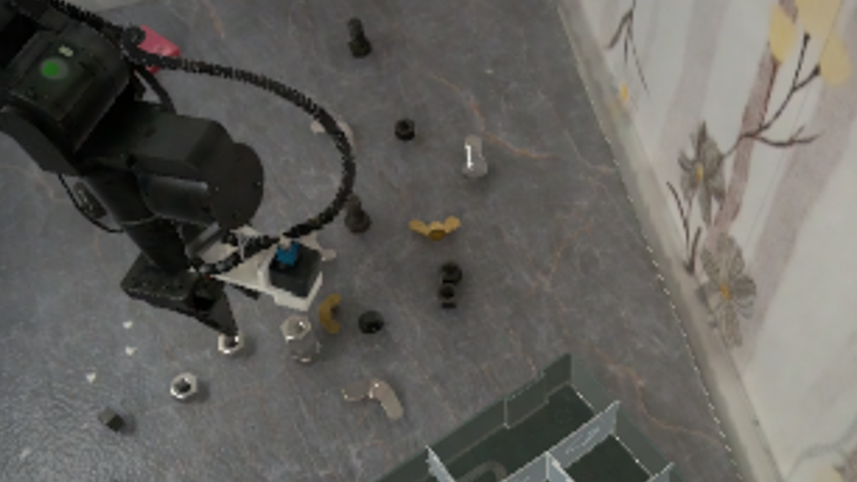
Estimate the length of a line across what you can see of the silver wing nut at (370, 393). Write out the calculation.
Physical span ≈ 5.0 cm
Opposite edges: (351, 384), (403, 408)
Span in the image = √((403 − 351)² + (408 − 384)²) = 57 px
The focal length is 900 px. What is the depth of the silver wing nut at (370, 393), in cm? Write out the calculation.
Depth = focal length × physical span ÷ span in the image = 900 × 5.0 ÷ 57 = 78.9 cm
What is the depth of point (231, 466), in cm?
77.5
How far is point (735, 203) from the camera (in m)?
0.764
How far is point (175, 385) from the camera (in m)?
0.803
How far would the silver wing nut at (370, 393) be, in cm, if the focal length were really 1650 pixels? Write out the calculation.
Depth = focal length × physical span ÷ span in the image = 1650 × 5.0 ÷ 57 = 144.7 cm
